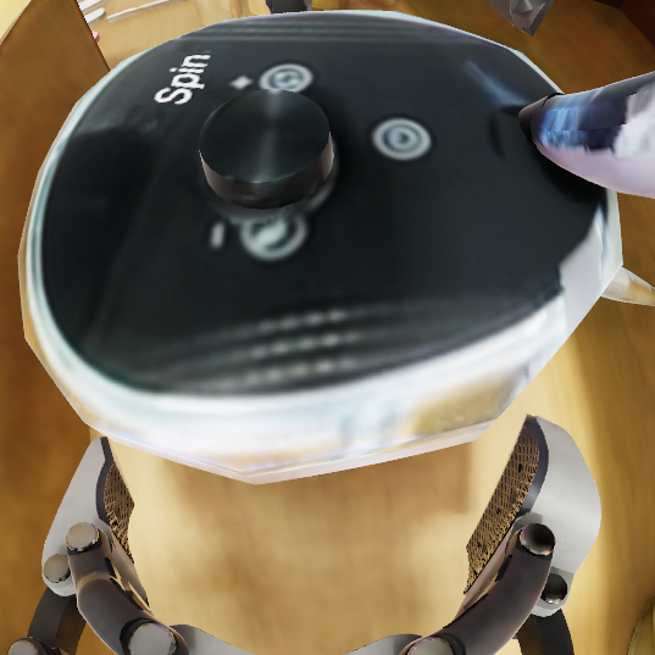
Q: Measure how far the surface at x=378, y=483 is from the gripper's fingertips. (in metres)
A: 0.046 meters.
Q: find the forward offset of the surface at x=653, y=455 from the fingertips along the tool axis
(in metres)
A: 0.006 meters.
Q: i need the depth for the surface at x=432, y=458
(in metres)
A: 0.153 meters.
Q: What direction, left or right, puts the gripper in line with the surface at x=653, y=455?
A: Right.
